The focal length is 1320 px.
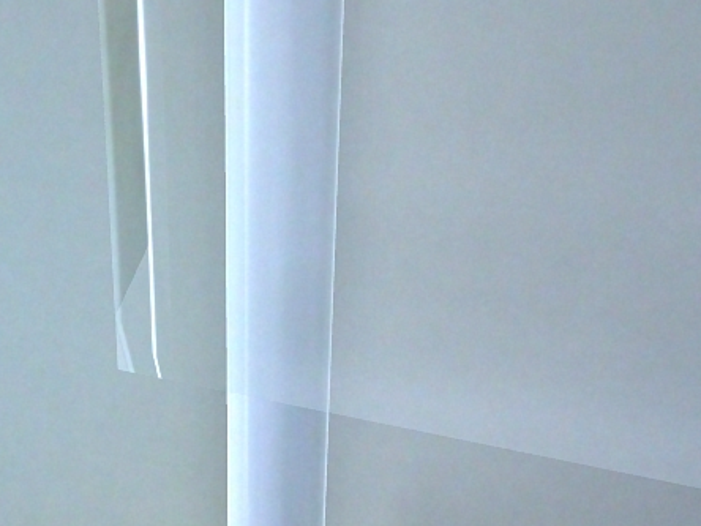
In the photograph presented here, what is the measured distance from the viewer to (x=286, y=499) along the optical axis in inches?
3.97

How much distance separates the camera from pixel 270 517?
0.102 meters

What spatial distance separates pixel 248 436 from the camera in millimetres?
99

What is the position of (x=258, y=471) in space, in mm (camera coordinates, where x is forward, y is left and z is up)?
(100, 7, -16)

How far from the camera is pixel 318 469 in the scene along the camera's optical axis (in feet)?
0.334

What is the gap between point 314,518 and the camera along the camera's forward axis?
10.4 cm

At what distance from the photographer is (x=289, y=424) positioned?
9.8cm

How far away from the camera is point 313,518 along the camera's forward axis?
0.340 feet

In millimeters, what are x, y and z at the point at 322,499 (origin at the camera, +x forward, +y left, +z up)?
(104, 2, -19)

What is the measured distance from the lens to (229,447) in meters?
0.102

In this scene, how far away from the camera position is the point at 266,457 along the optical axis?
99mm

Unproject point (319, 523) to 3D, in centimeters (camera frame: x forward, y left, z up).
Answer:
(10.5, 0.2, -2.1)
